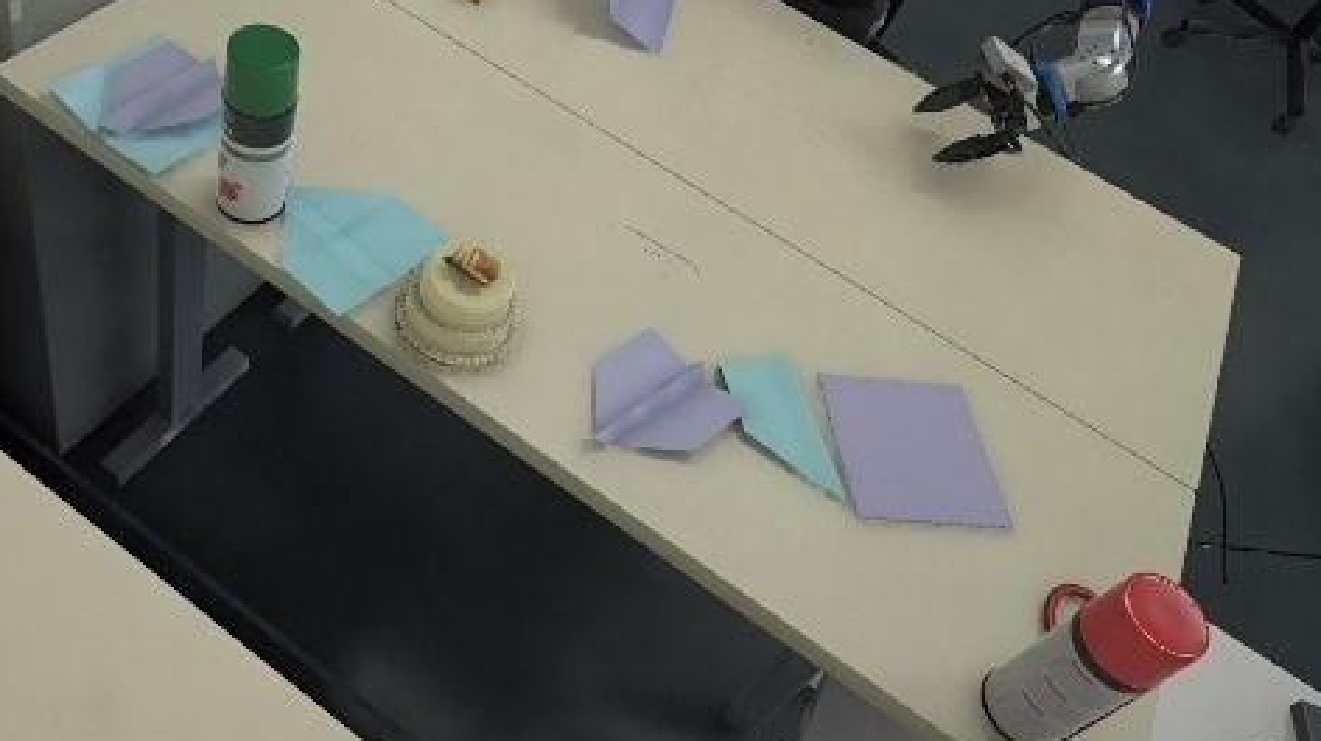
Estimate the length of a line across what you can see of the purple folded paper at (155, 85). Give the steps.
Actual span ≈ 10.3 cm
Edge pixels: (109, 94), (217, 75)
Apparent span = √((217 - 109)² + (94 - 75)²) = 110 px
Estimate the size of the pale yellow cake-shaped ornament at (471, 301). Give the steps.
Actual span ≈ 10.7 cm
Edge pixels: (418, 354), (509, 264)
Apparent span = √((509 - 418)² + (354 - 264)²) = 128 px
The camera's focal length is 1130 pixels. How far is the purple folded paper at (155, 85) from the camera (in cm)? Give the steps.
Distance = focal length · actual span / apparent span = 1130 · 10.3 / 110 = 105.8 cm
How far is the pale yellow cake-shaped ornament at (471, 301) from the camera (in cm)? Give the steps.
Distance = focal length · actual span / apparent span = 1130 · 10.7 / 128 = 94.5 cm
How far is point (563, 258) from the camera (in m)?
1.068
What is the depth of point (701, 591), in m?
1.732
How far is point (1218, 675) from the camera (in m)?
1.101
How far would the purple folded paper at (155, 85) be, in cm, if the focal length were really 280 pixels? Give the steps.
Distance = focal length · actual span / apparent span = 280 · 10.3 / 110 = 26.2 cm
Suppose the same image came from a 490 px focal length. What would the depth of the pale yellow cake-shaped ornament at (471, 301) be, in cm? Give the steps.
Distance = focal length · actual span / apparent span = 490 · 10.7 / 128 = 41.0 cm
